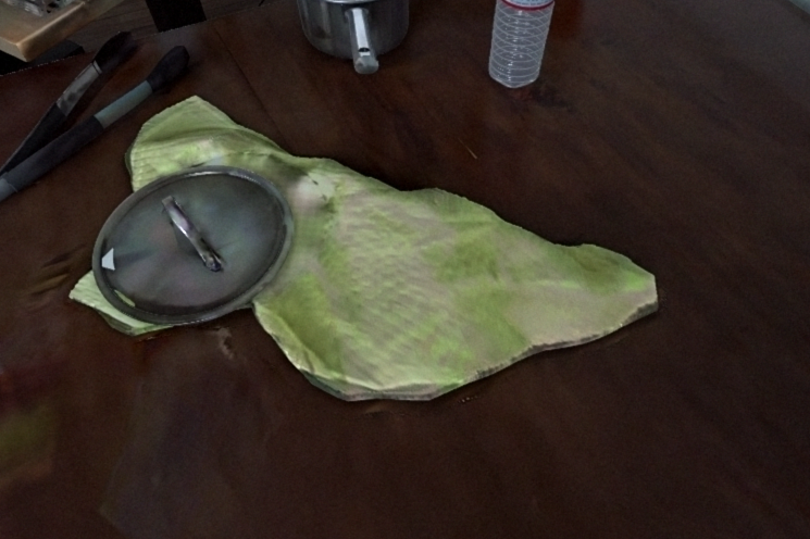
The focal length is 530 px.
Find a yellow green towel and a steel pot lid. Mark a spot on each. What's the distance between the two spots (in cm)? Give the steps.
Yellow green towel: at (387, 288), depth: about 48.4 cm
Steel pot lid: at (191, 246), depth: about 50.8 cm
Gap in the image plane: about 19.5 cm
Depth gap = 50.8 - 48.4 = 2.4 cm
Total distance = sqrt(gap in the image plane^2 + depth gap^2) = sqrt(19.5^2 + 2.4^2) = 19.6 cm
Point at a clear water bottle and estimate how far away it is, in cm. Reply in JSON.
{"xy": [532, 2], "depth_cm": 56.5}
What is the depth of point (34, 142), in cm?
57.9
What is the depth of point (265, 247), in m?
0.514
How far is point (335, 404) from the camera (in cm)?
45.4
